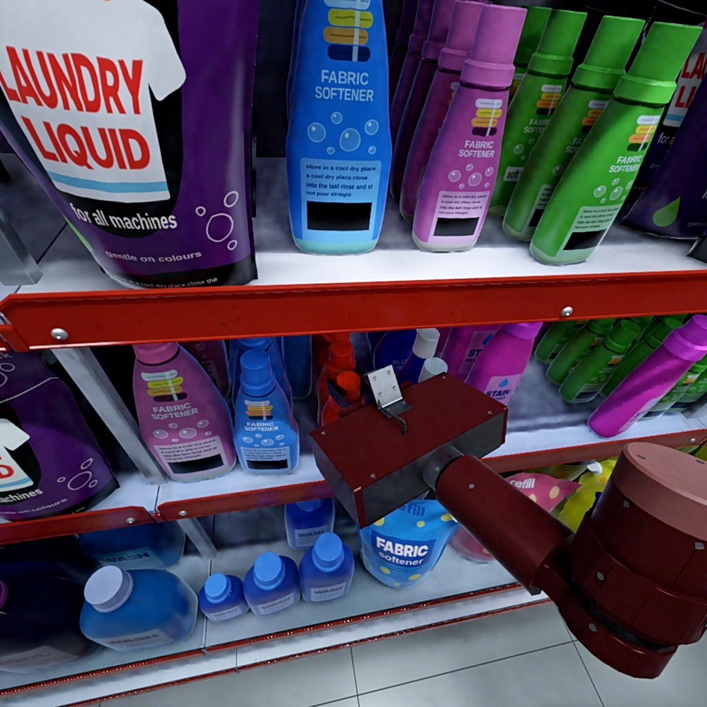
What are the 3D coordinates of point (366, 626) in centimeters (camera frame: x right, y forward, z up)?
(3.4, 94.2, -69.5)

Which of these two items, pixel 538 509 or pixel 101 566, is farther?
pixel 101 566

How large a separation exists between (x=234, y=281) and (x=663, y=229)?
440 millimetres

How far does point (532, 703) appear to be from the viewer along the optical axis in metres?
0.917

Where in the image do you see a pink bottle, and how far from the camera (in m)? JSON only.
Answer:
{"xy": [189, 402], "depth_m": 0.395}

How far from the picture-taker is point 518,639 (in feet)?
3.302

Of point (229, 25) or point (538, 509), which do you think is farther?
point (538, 509)

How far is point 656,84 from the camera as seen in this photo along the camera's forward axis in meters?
0.249

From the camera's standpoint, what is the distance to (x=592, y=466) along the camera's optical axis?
64.4 centimetres

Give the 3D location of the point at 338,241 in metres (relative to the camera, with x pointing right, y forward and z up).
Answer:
(-0.013, 0.317, 0.096)

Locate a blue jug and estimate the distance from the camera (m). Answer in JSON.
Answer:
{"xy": [117, 599], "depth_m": 0.488}

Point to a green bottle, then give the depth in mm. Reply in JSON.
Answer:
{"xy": [582, 384], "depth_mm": 619}

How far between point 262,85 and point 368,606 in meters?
0.842

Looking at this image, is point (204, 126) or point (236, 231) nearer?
point (204, 126)

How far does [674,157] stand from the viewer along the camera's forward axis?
1.179 ft

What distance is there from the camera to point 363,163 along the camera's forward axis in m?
0.275

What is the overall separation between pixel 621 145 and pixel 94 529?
679 mm

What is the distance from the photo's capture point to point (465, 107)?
0.267 m

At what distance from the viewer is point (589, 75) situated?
283 mm

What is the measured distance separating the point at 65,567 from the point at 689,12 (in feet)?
3.468
